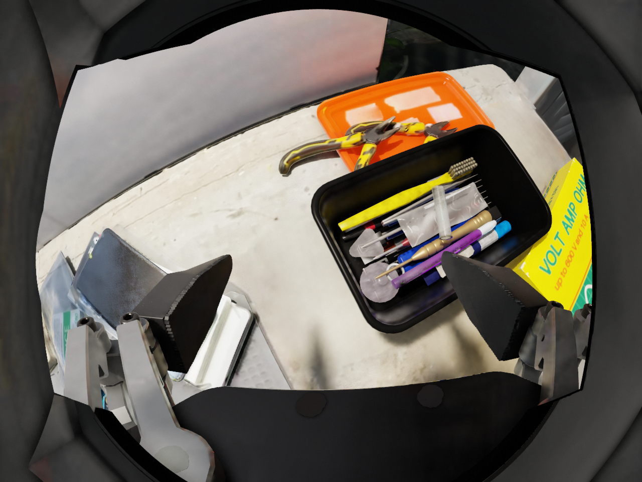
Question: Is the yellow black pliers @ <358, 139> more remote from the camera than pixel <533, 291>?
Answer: yes

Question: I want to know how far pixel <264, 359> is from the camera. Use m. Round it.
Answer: 0.23 m

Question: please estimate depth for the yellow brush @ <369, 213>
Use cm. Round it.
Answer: 24 cm

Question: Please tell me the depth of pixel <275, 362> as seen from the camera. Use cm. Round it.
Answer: 22 cm

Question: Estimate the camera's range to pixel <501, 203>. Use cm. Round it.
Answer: 25 cm

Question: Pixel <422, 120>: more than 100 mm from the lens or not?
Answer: yes

